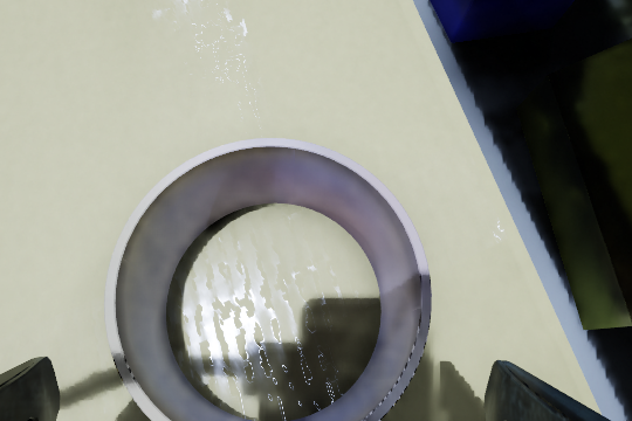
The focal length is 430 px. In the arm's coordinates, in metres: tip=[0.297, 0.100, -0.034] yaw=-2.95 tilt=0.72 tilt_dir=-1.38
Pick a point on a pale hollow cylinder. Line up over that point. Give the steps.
Pale hollow cylinder: at (155, 221)
Where the gripper would land: (276, 374)
Offset right in the image ~ -0.035 m
Offset up in the image ~ 0.042 m
Image right, in the arm's axes = (cos(yaw), sin(yaw)) = (cos(-2.95), sin(-2.95)) = (-0.982, -0.190)
Image up, in the arm's axes = (-sin(yaw), cos(yaw)) = (0.190, -0.982)
Move = offset right * image right + offset up * image up = -0.035 * (-0.982, -0.190) + 0.042 * (0.190, -0.982) = (0.042, -0.035) m
Target = tip + move = (0.297, 0.100) + (0.042, -0.035) = (0.339, 0.065) m
Length of the move = sqrt(0.042**2 + (-0.035)**2) = 0.055 m
Lined up before moving (within 0.02 m)? 0.055 >= 0.02, so no
